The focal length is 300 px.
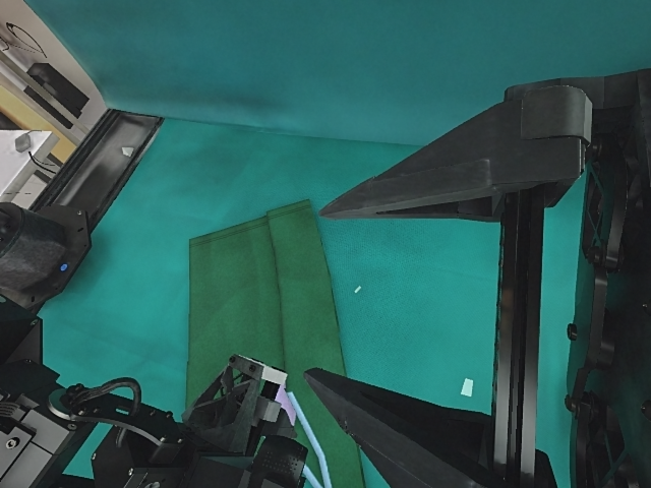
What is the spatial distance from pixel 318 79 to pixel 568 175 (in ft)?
1.700

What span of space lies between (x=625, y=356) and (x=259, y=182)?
0.560 m

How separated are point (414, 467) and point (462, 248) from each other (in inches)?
16.07

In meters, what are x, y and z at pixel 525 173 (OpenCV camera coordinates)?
(0.055, -0.019, 0.084)

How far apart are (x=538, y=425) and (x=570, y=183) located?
388 millimetres

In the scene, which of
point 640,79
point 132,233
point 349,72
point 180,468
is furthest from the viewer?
point 132,233

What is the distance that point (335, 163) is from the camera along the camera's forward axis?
0.570 m

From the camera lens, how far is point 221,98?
615mm

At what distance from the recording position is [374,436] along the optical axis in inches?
4.13

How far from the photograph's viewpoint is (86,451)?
417 millimetres

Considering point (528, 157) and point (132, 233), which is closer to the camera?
point (528, 157)

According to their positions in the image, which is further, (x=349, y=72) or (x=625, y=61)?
(x=349, y=72)

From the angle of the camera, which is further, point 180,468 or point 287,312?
point 287,312

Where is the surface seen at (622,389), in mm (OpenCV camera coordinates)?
(78, 39, 81)

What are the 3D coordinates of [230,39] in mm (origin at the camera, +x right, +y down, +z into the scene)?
(-155, -334, 497)

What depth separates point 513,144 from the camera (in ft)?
0.283

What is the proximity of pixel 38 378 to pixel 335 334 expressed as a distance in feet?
1.013

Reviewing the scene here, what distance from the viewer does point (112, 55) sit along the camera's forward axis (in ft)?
2.005

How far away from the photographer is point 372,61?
468mm

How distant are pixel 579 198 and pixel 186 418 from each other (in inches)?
22.73

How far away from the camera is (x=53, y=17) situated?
57.4 centimetres

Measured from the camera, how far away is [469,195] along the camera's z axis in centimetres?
9.8

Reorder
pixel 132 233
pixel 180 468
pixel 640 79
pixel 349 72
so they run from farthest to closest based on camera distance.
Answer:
pixel 132 233, pixel 349 72, pixel 180 468, pixel 640 79
